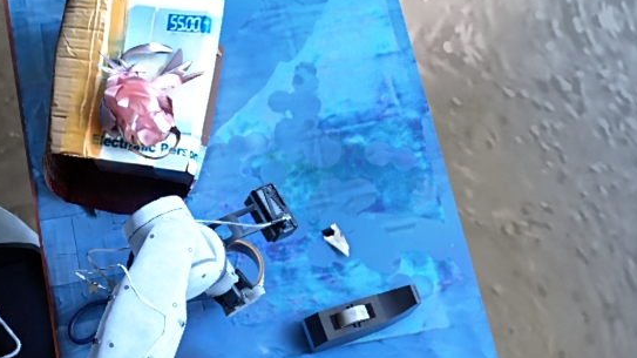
What's the physical length of the black tape dispenser (meters)?
Answer:
0.16 meters
What distance separates the black tape dispenser from the camera (meters)?
Answer:
1.22 meters
